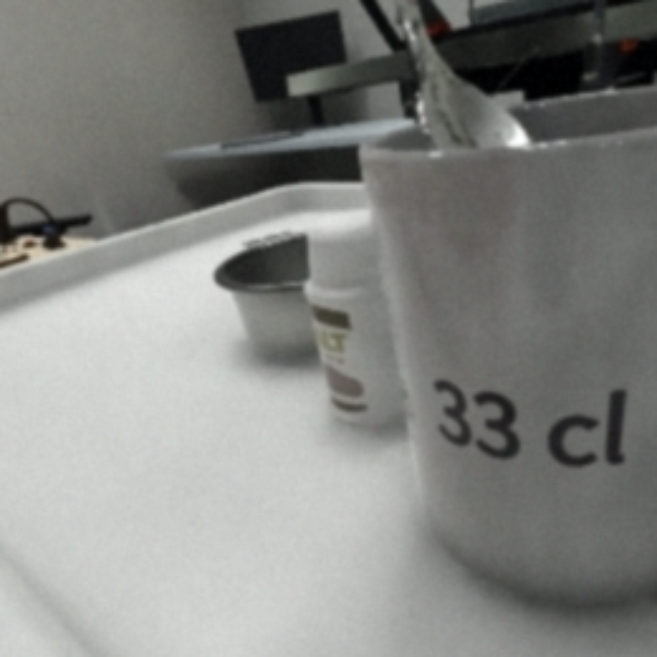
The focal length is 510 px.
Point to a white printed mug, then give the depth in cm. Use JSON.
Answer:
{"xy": [630, 289], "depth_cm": 7.0}

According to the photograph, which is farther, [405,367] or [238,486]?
[238,486]

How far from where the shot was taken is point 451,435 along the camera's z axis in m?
0.10

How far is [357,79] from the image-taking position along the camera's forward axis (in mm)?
674

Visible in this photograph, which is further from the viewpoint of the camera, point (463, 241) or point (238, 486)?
point (238, 486)

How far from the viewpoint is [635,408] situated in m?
0.08

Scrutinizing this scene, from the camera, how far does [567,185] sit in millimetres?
68

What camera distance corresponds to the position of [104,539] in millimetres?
162

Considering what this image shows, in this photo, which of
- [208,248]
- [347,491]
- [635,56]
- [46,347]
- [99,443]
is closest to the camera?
[347,491]

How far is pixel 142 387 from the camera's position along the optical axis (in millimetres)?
260

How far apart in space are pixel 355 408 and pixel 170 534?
0.07 metres

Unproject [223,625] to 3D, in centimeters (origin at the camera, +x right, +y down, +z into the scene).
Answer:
(-2.6, 7.4, 12.1)

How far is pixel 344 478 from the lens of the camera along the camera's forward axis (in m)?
0.16

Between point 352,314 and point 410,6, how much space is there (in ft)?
0.28

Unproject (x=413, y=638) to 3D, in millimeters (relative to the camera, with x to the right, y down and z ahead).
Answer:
(19, 70, 103)

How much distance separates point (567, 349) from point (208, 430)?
162 millimetres

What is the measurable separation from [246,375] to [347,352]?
0.09 m

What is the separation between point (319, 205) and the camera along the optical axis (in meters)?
0.61
